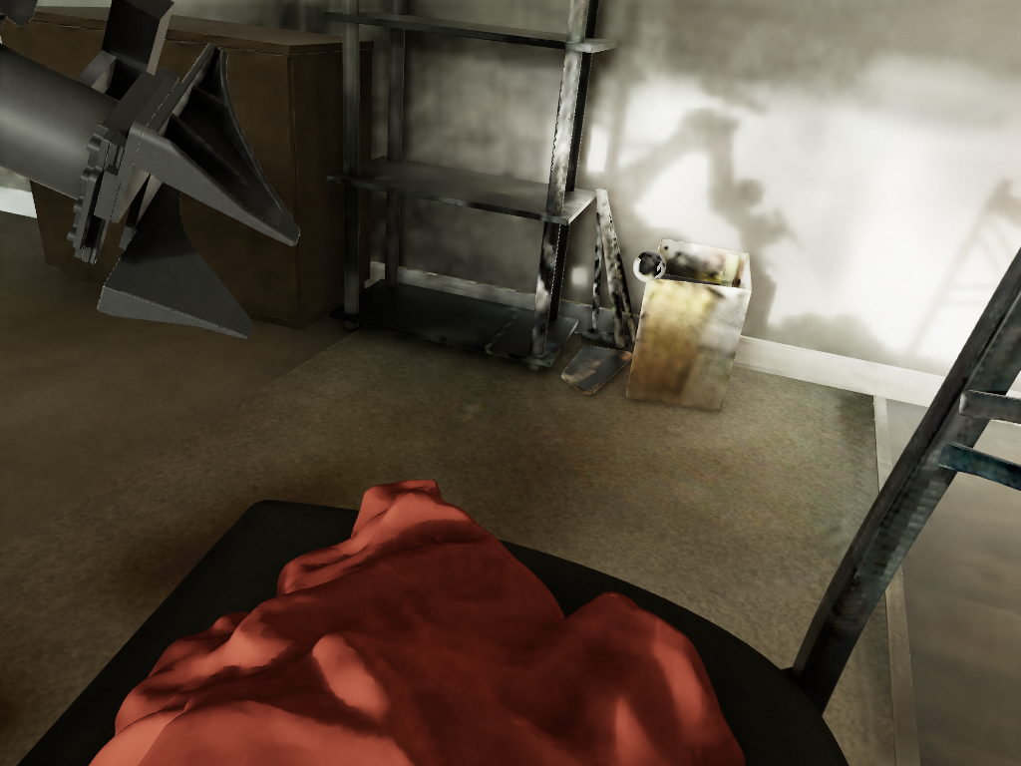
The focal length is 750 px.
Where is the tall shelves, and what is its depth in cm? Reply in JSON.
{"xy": [471, 319], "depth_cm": 203.2}
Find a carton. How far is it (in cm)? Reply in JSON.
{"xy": [688, 348], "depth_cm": 173.5}
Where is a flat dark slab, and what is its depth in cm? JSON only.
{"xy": [589, 365], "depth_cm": 192.9}
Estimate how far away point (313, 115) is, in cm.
176.6
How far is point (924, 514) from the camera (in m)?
0.459
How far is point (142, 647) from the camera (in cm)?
45.2
